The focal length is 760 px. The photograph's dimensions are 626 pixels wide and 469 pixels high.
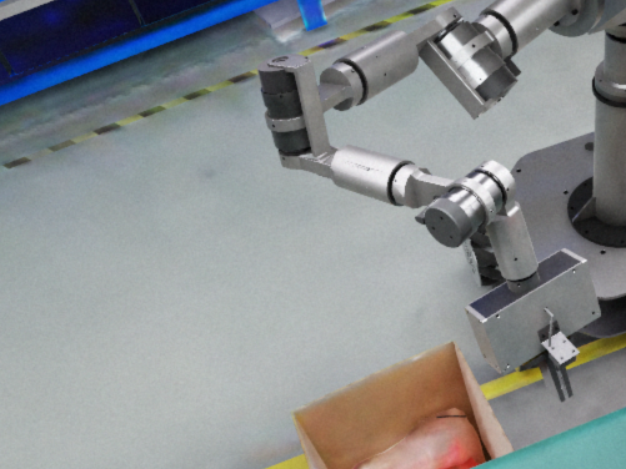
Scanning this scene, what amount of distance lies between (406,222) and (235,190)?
2.213 feet

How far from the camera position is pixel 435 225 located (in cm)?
77.3

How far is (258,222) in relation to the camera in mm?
2611

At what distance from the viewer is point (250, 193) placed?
2.719 m

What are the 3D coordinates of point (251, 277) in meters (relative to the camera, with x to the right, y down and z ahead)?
(-0.197, 0.140, 2.448)

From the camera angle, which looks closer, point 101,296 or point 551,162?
point 551,162

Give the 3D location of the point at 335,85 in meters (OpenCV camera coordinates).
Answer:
(0.030, -0.194, 1.003)

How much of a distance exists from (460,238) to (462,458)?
3.432 ft

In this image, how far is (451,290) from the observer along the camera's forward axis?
2203 millimetres

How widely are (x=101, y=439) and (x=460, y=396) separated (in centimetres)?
108.9

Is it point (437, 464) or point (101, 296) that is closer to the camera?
point (437, 464)

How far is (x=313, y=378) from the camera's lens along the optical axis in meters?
2.125

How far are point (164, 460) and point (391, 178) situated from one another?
1.493 meters

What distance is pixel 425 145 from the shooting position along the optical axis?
2649mm

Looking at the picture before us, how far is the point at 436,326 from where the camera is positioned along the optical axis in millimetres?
2132

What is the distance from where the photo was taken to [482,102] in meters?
1.086

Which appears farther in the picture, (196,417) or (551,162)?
(196,417)
